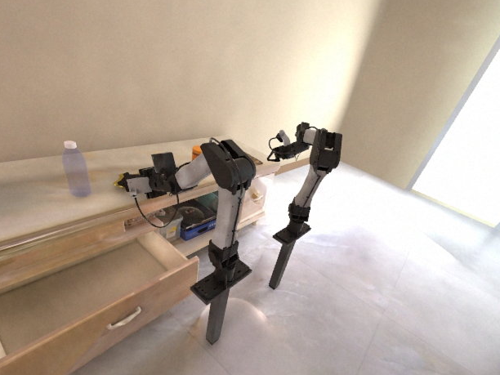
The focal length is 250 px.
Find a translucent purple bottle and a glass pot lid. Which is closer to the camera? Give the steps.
Translucent purple bottle: at (78, 184), depth ≈ 82.4 cm
Glass pot lid: at (189, 217), depth ≈ 131.1 cm
Comparison: 82.4 < 131.1
Closer: translucent purple bottle
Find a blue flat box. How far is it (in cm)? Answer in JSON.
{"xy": [192, 232], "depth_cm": 132.0}
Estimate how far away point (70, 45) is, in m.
0.919
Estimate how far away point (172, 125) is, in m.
1.403
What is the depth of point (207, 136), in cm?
163.7
